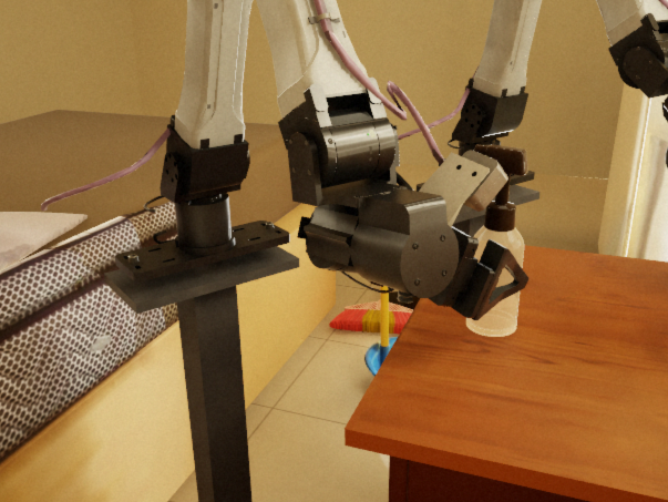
Distance of the broom at pixel [361, 315] from the lens in centimeters?
209.3 centimeters
Which of these two is further from the camera: the spot at [511, 337], the spot at [386, 125]?
The spot at [511, 337]
At what distance from the camera does the spot at [257, 145] appear in centimeters?
179.9 centimeters
I'd like the distance from the camera to the spot at [299, 98]. I need it in centimeters.
52.1 centimeters
